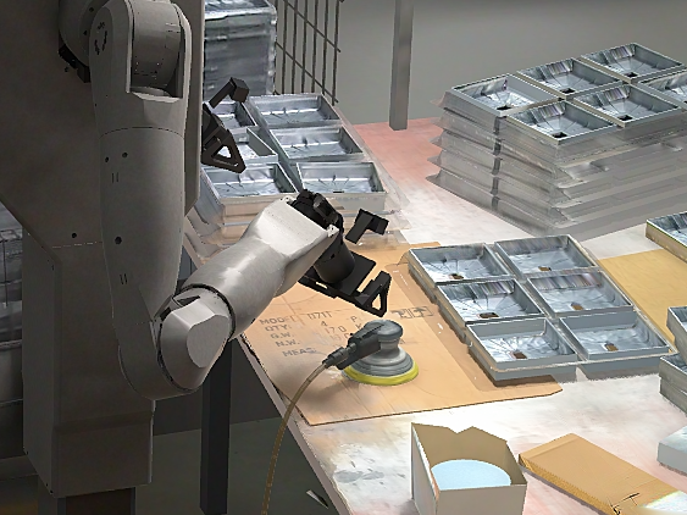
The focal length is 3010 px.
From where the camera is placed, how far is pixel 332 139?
5.172 meters

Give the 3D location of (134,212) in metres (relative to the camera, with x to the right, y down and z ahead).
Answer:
(-0.273, -0.058, 3.943)

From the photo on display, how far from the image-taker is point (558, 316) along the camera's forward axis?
15.363 feet

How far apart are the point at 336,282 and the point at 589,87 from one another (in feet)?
3.338

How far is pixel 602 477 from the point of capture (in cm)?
424.3

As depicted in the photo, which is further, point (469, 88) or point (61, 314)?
point (469, 88)

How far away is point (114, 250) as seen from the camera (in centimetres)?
394.9

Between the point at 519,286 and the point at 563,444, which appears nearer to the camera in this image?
the point at 563,444

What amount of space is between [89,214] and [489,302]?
77.5 cm

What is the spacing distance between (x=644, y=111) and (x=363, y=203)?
0.570 metres

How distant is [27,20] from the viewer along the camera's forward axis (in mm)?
4128

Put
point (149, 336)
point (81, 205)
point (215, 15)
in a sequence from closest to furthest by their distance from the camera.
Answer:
point (149, 336) → point (81, 205) → point (215, 15)

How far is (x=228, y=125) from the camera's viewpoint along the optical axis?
5219mm

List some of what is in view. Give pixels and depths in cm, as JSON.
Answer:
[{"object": "grey orbital sander", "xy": [361, 353], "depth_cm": 448.8}, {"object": "flat brown cardboard box", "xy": [600, 470], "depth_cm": 426.3}]

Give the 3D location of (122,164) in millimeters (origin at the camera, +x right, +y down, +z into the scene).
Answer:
(-291, -123, 3964)

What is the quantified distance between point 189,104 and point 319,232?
25.9cm

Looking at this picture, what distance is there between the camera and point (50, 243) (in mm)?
4281

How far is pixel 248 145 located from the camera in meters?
5.134
